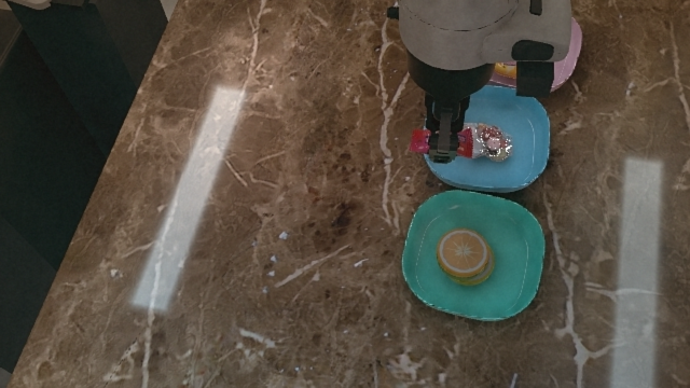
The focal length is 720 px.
sensor-to-yellow citrus slice seen at <490, 262> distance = 70.4 centimetres
the spot at <550, 281>–the spot at <242, 359> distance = 30.9 centimetres
the orange citrus slice seen at <457, 257> depth (from camera) = 69.1 centimetres
the spot at <370, 139> z-depth = 80.2 centimetres
the spot at <602, 212> camera depth = 73.8 centimetres
